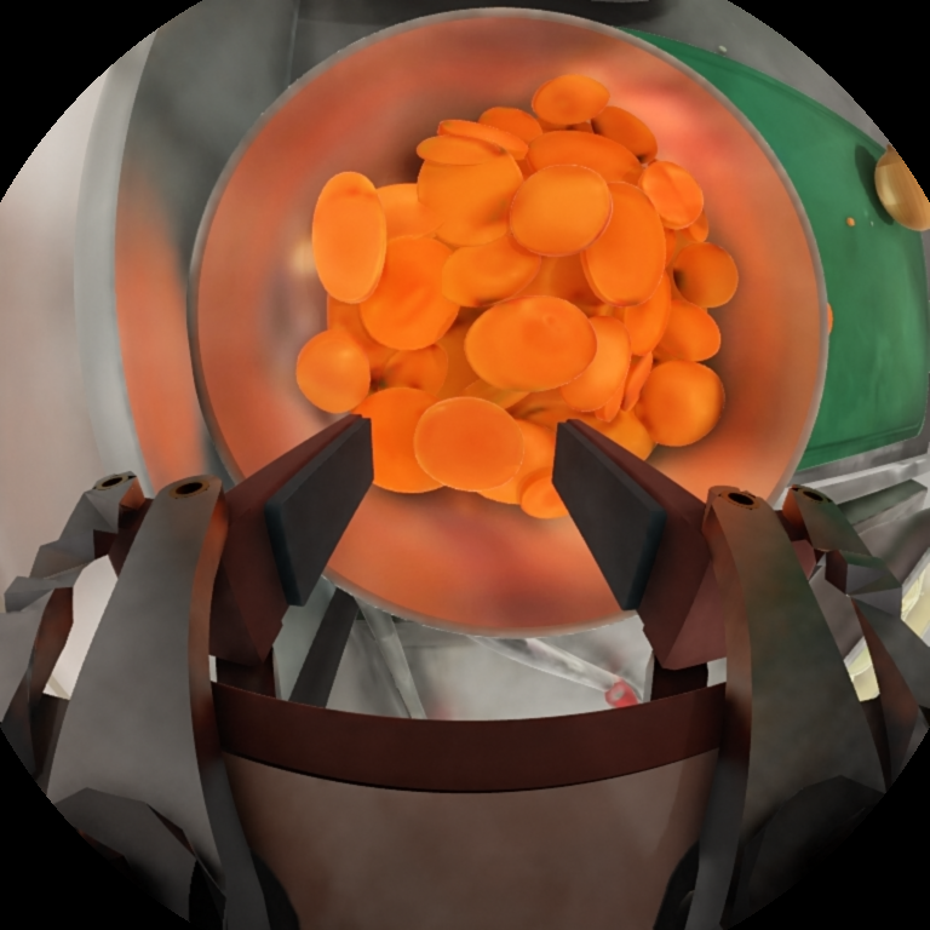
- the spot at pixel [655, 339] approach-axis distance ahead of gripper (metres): 0.03
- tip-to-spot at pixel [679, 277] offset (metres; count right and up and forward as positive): 0.10, 0.07, 0.05
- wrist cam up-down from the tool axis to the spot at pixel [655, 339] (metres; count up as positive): 0.04
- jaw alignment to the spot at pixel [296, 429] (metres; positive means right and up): -0.07, 0.00
